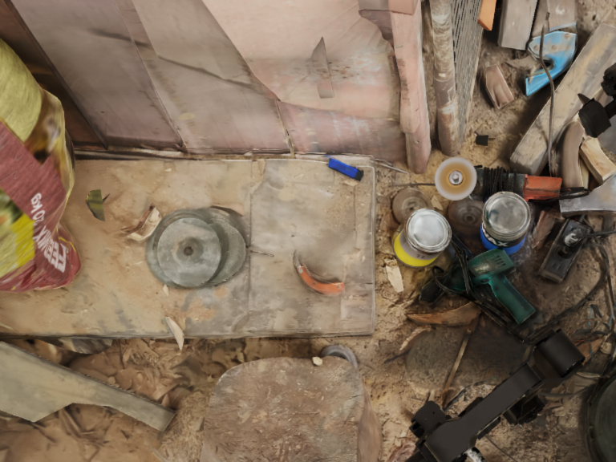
<question>What's the z-distance of the green power drill seen at (495,274) from the camera, in feet? Use a full sentence.</question>
<answer>The green power drill seen at (495,274) has a depth from the camera of 8.7 feet.</answer>
<question>depth of the long carved wooden blank seen at (45,381)
Give it in feet. Use a full sentence.</question>
<answer>The distance between the lens and the long carved wooden blank seen at (45,381) is 8.6 feet.</answer>
<question>Give me the direct distance from the green power drill seen at (495,274) to the long carved wooden blank seen at (45,381). Give it in feet. Use a full sentence.</question>
<answer>distance from the green power drill seen at (495,274) to the long carved wooden blank seen at (45,381) is roughly 3.0 feet</answer>
<question>Guess how far the point at (289,308) is from the lens. Give it in feet. Use a full sentence.</question>
<answer>The point at (289,308) is at a depth of 8.7 feet.</answer>
<question>Next, the distance between the point at (282,276) and the point at (174,331). Give it in feet. Use a full sentence.</question>
<answer>The distance of the point at (282,276) from the point at (174,331) is about 0.8 feet.</answer>
